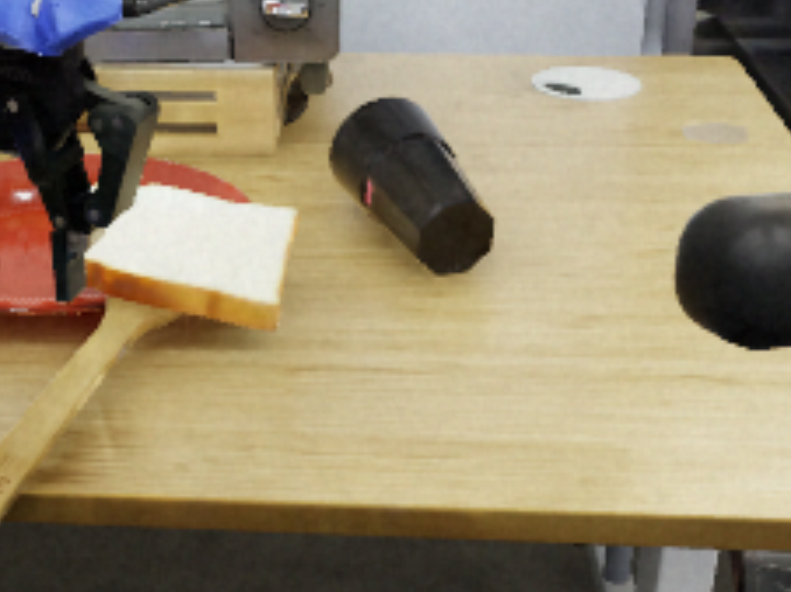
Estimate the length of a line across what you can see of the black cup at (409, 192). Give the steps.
Actual span ≈ 6.5 cm
Edges: (378, 224), (451, 151)
Span in pixels = √((451 - 378)² + (224 - 151)²) = 103 px
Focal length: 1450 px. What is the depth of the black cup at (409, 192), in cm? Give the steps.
Depth = focal length · actual span / span in pixels = 1450 · 6.5 / 103 = 91.5 cm
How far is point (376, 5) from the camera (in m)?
1.522
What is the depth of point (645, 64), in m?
1.290
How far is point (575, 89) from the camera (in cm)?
122.9
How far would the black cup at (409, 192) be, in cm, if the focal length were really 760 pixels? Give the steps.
Depth = focal length · actual span / span in pixels = 760 · 6.5 / 103 = 48.0 cm
